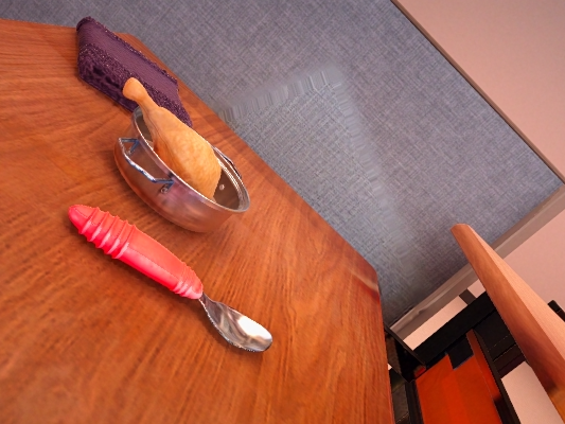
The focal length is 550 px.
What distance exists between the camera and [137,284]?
28.0cm

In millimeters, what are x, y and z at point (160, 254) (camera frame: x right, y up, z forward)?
(-62, -22, 283)

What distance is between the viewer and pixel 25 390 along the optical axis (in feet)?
0.62

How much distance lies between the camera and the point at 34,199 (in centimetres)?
26.9

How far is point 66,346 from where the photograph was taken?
0.22 metres

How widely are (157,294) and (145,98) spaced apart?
0.14m

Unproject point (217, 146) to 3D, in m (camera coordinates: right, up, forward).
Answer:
(-0.064, 0.064, 0.550)

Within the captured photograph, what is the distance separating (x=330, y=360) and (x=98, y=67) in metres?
0.27

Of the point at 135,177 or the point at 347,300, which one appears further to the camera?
the point at 347,300

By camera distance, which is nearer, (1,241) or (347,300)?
(1,241)

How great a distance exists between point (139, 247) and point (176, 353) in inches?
2.18

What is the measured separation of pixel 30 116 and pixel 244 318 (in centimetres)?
17.0

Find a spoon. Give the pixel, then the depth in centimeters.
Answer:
[113, 231], 27.3 centimeters

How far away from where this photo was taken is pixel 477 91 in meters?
0.60

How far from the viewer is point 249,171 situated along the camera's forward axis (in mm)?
570

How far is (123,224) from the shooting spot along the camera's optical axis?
0.921 feet

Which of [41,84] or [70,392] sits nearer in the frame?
[70,392]

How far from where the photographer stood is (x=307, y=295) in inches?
17.29
